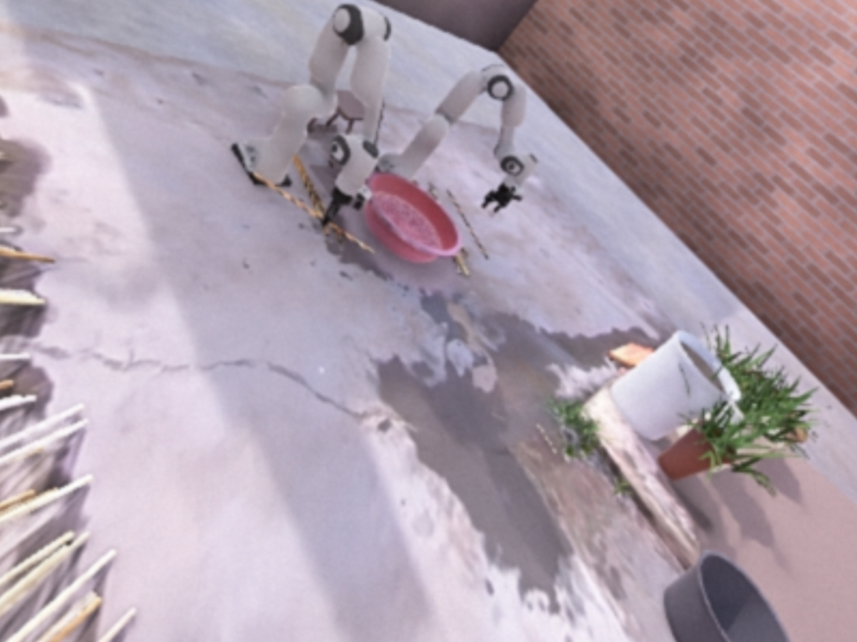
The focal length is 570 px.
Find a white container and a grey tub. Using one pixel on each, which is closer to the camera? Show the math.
White container: pixel (643, 387), depth ≈ 238.0 cm
Grey tub: pixel (729, 608), depth ≈ 191.9 cm
Depths: 191.9 < 238.0
Answer: grey tub
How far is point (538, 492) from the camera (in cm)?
185.6
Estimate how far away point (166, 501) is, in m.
1.172
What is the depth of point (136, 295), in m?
1.475
